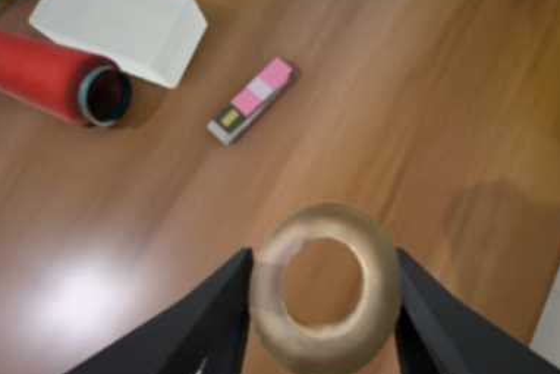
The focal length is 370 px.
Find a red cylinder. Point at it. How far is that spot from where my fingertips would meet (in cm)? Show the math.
Where the fingertips would meet: pixel (322, 263), depth ~ 11.3 cm
Red cylinder: pixel (32, 69), depth ~ 23.2 cm
Forward = object depth - fingertip depth = 23.2 - 11.3 = 11.9 cm
Right of the fingertips ~ -18.4 cm
Down from the fingertips ~ -8.8 cm
Distance = sqrt(forward**2 + right**2 + down**2) = sqrt(11.9**2 + (-18.4)**2 + (-8.8)**2) = 23.6 cm
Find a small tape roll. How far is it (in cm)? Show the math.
Location: (339, 352)
Edge pixels: (247, 297), (399, 286)
Size in the image = sqrt((399 - 247)**2 + (297 - 286)**2) = 152 px
Physical size ~ 4.1 cm
Depth = focal length * physical size / size in the image = 370 * 4.1 / 152 = 10.0 cm
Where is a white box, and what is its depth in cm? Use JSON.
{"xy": [96, 18], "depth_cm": 25.1}
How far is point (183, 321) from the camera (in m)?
0.068
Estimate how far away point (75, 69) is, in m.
0.229
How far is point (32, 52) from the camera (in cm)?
23.7
